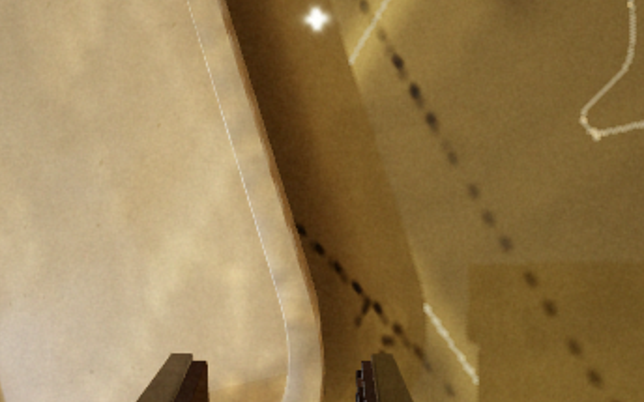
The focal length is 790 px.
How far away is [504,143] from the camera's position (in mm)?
146

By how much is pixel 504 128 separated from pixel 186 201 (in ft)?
0.37

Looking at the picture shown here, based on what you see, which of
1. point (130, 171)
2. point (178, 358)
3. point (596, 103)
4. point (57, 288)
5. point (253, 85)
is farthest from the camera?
point (57, 288)

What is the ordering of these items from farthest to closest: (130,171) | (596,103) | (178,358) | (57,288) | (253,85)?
1. (57,288)
2. (130,171)
3. (253,85)
4. (178,358)
5. (596,103)

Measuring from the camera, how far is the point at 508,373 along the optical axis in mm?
152

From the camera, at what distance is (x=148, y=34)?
232 millimetres

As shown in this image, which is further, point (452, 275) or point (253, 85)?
point (253, 85)

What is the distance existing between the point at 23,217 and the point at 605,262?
0.857 ft

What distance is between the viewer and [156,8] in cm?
22.7

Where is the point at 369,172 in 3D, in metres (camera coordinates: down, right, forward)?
(-0.006, 0.011, 0.174)

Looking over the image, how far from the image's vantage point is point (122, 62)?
0.25 meters

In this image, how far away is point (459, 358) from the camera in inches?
6.35

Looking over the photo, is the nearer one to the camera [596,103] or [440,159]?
[596,103]

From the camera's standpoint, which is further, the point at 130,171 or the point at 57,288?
the point at 57,288

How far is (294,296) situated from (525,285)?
1.96 inches

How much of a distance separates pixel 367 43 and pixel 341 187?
0.109 ft

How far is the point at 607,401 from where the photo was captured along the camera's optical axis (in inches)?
5.38

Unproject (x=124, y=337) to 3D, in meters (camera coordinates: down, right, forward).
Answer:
(0.048, -0.069, 0.275)

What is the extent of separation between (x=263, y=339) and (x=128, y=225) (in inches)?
2.93

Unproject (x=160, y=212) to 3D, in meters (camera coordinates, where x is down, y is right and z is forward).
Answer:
(0.004, -0.050, 0.242)

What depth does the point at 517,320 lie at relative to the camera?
0.15m

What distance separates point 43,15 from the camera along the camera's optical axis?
0.28 metres

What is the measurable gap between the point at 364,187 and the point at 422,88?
2.8 centimetres
